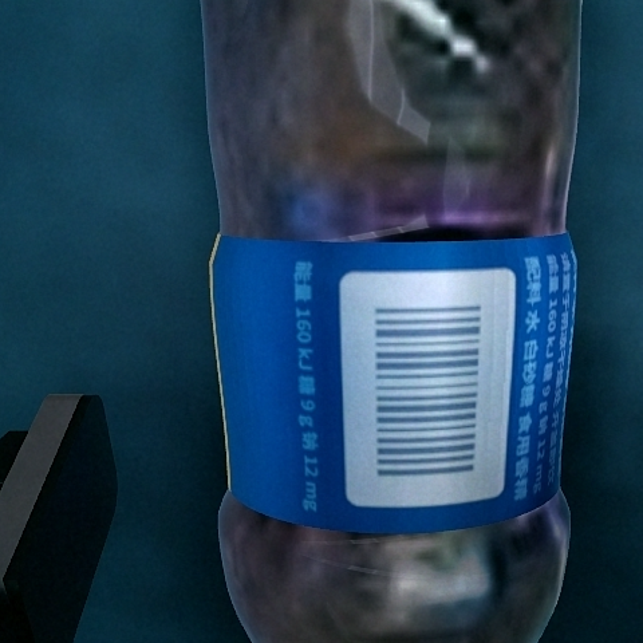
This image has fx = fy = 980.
lateral correction for the surface at (117,243): left
the surface at (59,373) left or right of hand: left
the surface at (117,243) distance to camera: 18.6 centimetres
